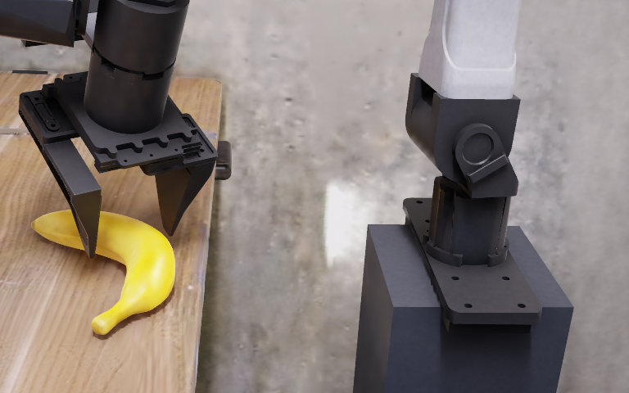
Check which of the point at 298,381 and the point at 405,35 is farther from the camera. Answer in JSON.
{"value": "point at 298,381"}
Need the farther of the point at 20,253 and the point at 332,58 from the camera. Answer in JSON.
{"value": "point at 332,58"}
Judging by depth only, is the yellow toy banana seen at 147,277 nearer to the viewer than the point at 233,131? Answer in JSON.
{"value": true}
